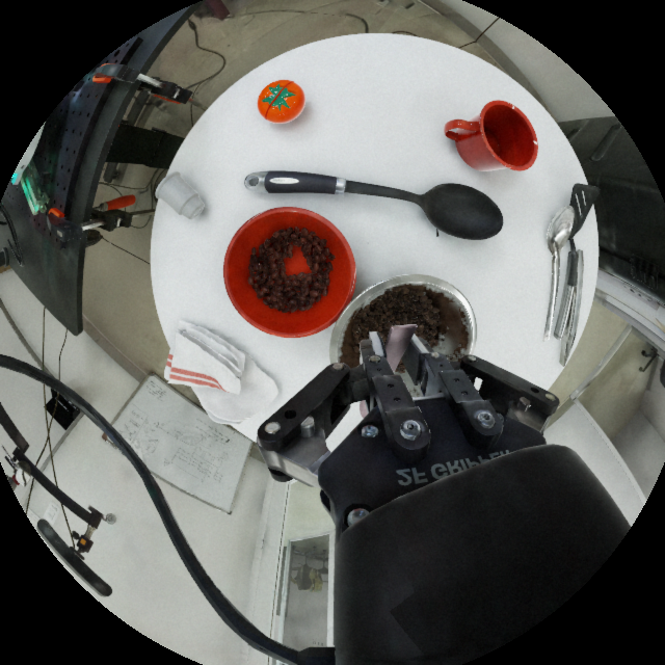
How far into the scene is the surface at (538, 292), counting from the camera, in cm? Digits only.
33.2
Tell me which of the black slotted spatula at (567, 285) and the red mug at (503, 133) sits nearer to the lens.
red mug
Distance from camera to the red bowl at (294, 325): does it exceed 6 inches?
yes
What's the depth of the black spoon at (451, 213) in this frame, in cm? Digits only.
28.2
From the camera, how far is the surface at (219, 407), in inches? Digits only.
15.0
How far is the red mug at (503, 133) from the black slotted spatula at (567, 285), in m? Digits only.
0.298
